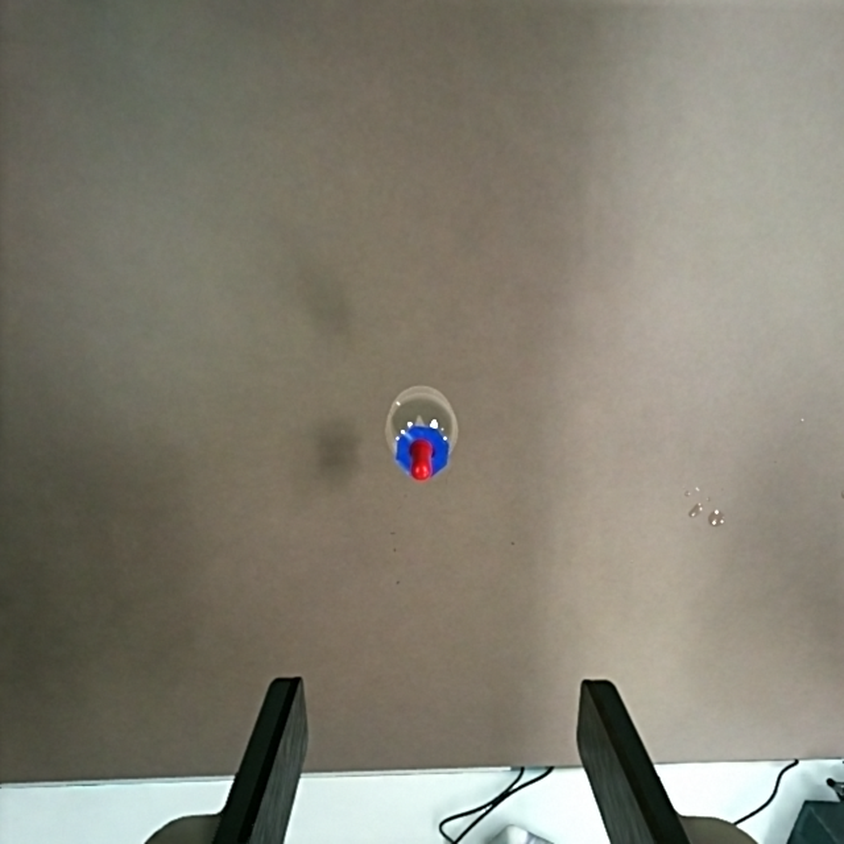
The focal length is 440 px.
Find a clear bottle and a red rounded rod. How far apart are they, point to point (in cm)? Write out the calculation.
Clear bottle: pixel (430, 423), depth ≈ 32.4 cm
Red rounded rod: pixel (418, 459), depth ≈ 26.3 cm
Difference in the image plane ≈ 2.3 cm
Depth difference = 32.4 - 26.3 = 6.1 cm
Total distance = √(difference in the image plane² + depth difference²) = √(2.3² + 6.1²) = 6.5 cm
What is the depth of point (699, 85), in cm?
33.4
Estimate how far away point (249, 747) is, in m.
0.086
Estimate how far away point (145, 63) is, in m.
0.326
